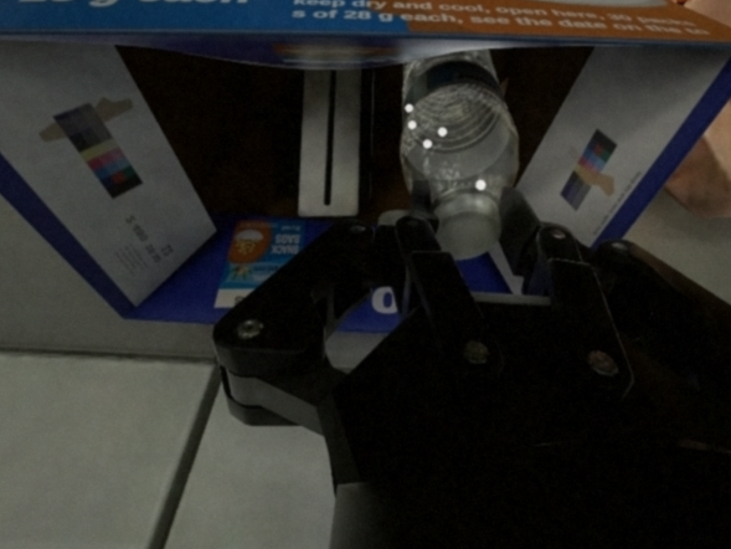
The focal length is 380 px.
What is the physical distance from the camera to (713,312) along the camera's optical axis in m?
0.092

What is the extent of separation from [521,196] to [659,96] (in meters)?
0.063

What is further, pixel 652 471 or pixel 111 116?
pixel 111 116

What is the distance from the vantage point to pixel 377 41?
4.11 inches

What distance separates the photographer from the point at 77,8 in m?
0.111

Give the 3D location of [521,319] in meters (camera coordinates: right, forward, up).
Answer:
(0.039, 0.093, -0.010)

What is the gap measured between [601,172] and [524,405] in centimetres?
13.1

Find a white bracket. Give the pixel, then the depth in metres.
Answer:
(308,174), 0.267 metres

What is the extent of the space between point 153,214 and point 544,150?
0.210m

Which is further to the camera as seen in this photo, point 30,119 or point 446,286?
point 30,119

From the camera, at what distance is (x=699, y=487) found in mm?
38

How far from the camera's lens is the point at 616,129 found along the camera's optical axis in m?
0.145

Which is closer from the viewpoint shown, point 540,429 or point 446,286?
point 540,429

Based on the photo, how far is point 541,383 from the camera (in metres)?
0.079

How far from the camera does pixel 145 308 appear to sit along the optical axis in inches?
9.06

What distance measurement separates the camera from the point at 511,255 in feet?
0.472

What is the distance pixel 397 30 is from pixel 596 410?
0.105 m

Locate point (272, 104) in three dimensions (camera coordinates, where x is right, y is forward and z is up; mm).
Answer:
(-85, 353, 166)
